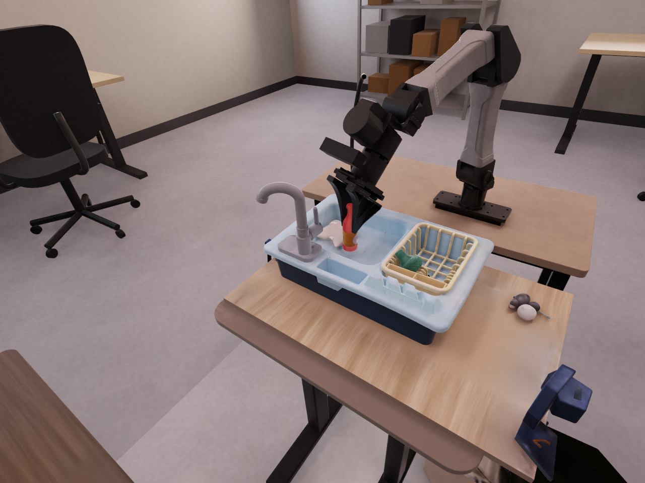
**Question:** Say how far the red bottle @ (351,243) is from the gray faucet spout @ (286,189).
**Answer:** 0.208 m

**Question:** Not the pixel distance, the real one: how far is the blue clamp @ (557,391) from the spot at (483,196)?
**Answer:** 0.590 m

**Question:** Tell me if the green toy broccoli @ (408,263) is nearer to the camera than 2 m.
**Answer:** Yes

